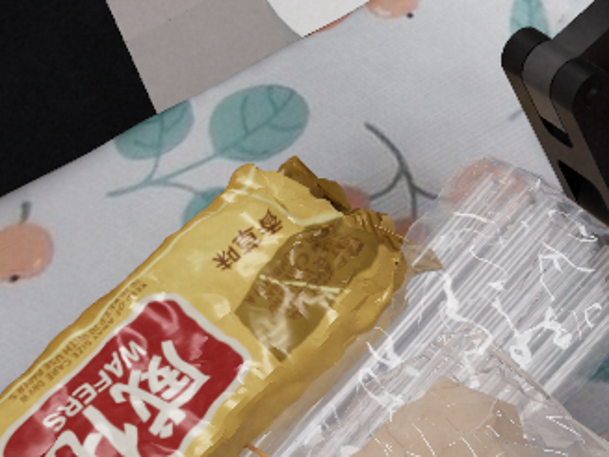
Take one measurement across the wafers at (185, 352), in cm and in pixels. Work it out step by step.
Actual size ≈ 6.0 cm
Edge pixels: (120, 284), (261, 432)
Size in the image = √((261 - 120)² + (432 - 284)²) = 204 px
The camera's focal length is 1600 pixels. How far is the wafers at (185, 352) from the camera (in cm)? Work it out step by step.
Distance = focal length × actual size / size in the image = 1600 × 6.0 / 204 = 47.1 cm
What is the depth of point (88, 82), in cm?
72.5
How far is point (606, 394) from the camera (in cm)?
46.8
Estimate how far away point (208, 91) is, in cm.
55.7
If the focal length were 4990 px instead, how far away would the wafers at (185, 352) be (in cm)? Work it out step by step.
Distance = focal length × actual size / size in the image = 4990 × 6.0 / 204 = 146.8 cm
